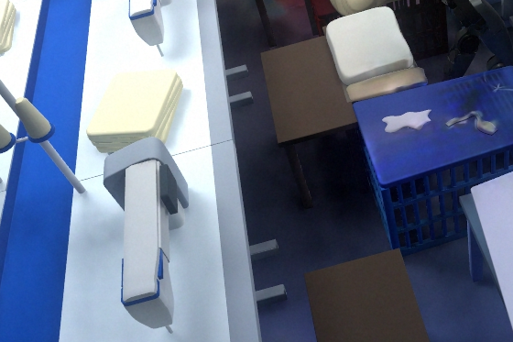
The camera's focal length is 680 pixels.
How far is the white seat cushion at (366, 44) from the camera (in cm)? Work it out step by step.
Actual span ≈ 29.6 cm
Opposite edges: (332, 55), (402, 34)
Apparent span = √((402 - 332)² + (55 - 34)²) = 73 px
Depth = focal length · actual span / apparent span = 680 · 29.6 / 73 = 275.7 cm
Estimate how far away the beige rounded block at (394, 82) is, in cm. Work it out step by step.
Actual span ≈ 30.7 cm
Opposite edges: (348, 93), (425, 75)
Apparent span = √((425 - 348)² + (93 - 75)²) = 79 px
Depth = focal length · actual span / apparent span = 680 · 30.7 / 79 = 264.3 cm
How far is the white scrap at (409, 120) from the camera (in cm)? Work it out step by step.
Actual span ≈ 16.0 cm
Opposite edges: (386, 123), (430, 119)
Apparent span = √((430 - 386)² + (123 - 119)²) = 44 px
Depth = focal length · actual span / apparent span = 680 · 16.0 / 44 = 247.3 cm
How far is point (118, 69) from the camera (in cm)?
252.7
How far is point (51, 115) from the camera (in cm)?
250.6
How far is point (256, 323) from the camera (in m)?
1.695
